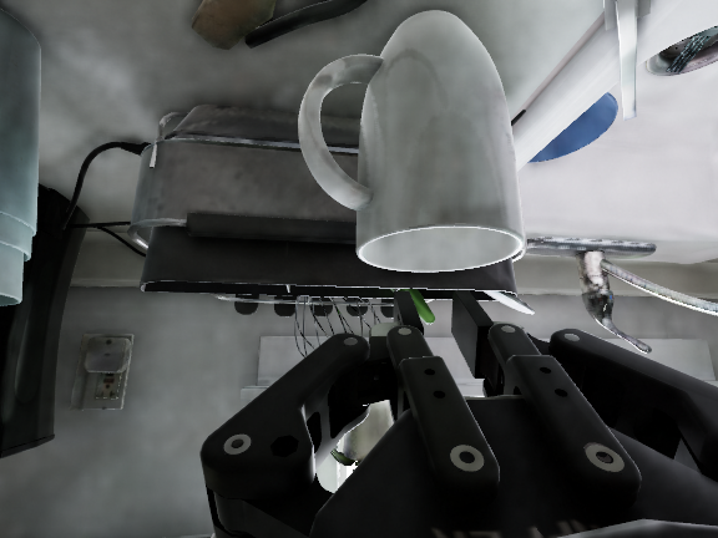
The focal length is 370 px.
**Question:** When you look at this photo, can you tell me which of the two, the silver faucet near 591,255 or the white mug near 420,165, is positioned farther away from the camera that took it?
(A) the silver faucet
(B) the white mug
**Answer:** A

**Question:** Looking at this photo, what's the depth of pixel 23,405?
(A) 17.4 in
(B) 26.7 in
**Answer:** A

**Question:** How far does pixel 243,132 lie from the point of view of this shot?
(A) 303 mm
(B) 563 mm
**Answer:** A

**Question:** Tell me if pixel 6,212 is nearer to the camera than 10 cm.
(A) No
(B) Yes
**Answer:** A

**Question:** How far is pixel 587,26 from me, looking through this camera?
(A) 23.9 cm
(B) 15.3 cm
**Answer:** A

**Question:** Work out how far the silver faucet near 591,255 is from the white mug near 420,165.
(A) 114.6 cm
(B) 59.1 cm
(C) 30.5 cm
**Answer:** B

